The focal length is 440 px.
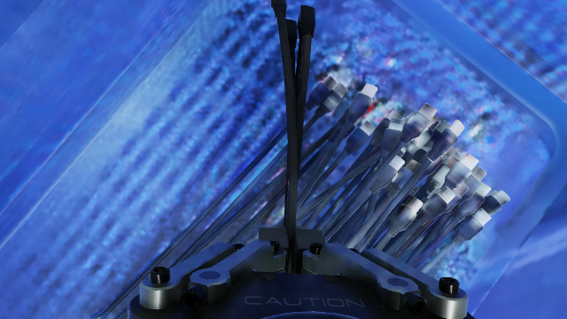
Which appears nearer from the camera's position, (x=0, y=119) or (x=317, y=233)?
(x=317, y=233)

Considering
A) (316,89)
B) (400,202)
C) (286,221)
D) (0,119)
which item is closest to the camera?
(286,221)

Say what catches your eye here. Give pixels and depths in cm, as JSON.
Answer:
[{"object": "black cable plug", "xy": [306, 13], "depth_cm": 21.6}, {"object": "dark grey wire", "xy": [291, 170], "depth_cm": 18.9}]

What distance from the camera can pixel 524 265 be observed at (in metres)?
0.264

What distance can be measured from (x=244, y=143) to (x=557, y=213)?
0.202 meters

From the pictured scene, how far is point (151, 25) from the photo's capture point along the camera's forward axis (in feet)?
0.876

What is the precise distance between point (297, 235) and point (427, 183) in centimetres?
12.7

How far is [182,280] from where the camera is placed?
4.68 inches

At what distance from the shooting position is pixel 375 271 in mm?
129

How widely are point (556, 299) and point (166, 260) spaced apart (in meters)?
0.227

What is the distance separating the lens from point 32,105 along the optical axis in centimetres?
22.7

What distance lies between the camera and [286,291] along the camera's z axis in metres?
0.126

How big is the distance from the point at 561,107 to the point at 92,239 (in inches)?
12.54

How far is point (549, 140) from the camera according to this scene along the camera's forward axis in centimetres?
30.1

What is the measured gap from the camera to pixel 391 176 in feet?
0.844

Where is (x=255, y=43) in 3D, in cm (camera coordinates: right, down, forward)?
(-1.9, -7.9, 29.8)

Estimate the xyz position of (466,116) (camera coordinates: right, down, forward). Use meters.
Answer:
(0.126, -0.030, 0.300)

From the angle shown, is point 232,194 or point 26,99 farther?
point 232,194
